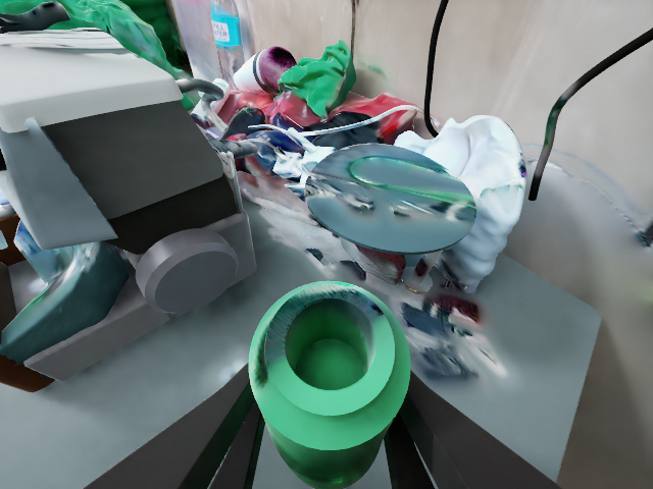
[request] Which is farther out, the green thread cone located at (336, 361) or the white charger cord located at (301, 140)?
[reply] The white charger cord lies farther out.
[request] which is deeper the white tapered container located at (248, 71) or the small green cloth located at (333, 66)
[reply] I'd go with the white tapered container.
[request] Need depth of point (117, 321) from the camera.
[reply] 21.8 cm from the camera.
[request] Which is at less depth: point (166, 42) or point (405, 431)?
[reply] Going with point (405, 431).
